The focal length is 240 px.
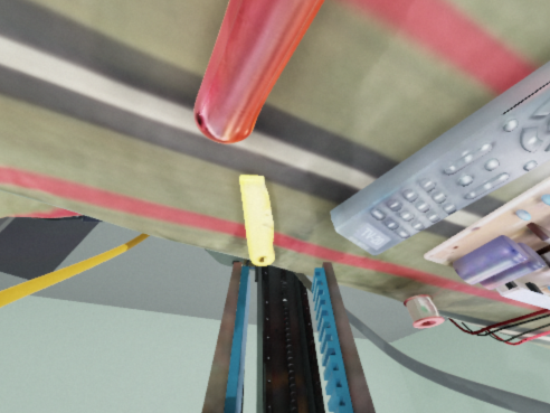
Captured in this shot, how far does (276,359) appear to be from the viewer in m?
0.596

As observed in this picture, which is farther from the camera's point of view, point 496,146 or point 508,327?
point 508,327

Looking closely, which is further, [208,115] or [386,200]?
[386,200]

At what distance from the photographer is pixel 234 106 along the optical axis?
0.242ft

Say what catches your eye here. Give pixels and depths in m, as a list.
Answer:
- yellow handle [252,199]: 0.134 m
- red-orange tool handle [250,34]: 0.059 m
- grey remote control [527,122]: 0.096 m
- solder spool [417,309]: 0.248 m

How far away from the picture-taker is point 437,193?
4.69 inches

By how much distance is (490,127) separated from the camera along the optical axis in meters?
0.096

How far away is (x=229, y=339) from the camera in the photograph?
8.1 centimetres

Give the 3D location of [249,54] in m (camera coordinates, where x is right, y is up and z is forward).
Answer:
(-0.007, 0.043, 0.063)

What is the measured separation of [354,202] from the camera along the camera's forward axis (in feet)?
0.434

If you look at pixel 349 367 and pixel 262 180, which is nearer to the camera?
pixel 349 367

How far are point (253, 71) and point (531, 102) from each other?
0.108m

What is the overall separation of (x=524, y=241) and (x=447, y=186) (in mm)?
128

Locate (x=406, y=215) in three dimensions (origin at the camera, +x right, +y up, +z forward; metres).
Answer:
(0.070, -0.004, 0.129)

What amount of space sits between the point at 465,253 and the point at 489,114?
137 mm

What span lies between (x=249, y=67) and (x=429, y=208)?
11.7 cm

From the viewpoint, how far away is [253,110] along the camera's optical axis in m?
0.077

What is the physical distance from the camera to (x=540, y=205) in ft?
0.508
